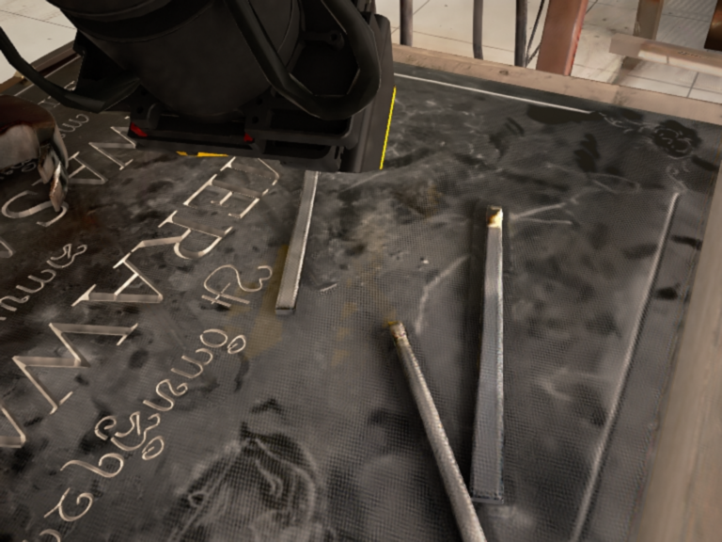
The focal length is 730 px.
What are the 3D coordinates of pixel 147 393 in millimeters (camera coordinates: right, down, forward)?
(-78, 45, 269)

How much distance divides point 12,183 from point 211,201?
0.106 m

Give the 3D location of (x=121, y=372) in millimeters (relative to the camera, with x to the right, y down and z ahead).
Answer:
(-90, 38, 277)

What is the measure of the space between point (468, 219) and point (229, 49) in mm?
165

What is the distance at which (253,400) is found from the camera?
0.265m

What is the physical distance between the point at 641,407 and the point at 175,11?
0.648 ft

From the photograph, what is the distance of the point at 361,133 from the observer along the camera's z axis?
0.847ft

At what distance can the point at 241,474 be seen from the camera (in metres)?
0.242

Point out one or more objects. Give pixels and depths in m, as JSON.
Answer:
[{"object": "chisel", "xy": [308, 204], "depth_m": 0.343}]

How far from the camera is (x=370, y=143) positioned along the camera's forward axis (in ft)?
0.873

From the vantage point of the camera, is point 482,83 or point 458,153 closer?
point 458,153

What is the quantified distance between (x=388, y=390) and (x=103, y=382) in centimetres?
10.6

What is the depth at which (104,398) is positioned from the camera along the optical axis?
0.878 ft

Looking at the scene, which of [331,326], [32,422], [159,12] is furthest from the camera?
[331,326]

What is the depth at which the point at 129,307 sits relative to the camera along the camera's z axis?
302 millimetres

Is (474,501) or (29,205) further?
(29,205)

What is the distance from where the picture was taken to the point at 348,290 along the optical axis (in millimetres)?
305

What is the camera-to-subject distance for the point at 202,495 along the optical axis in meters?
0.237
